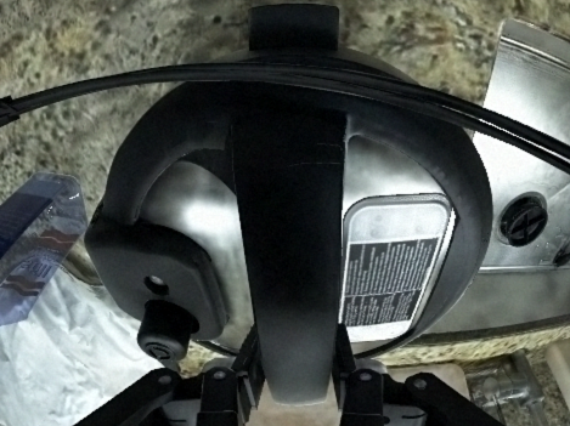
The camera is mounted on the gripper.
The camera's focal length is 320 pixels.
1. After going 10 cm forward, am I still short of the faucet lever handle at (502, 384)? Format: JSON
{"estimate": true}
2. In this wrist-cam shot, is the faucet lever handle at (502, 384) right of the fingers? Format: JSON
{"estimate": true}
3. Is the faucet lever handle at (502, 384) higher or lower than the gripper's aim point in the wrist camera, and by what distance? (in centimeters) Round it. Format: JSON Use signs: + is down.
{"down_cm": 24}
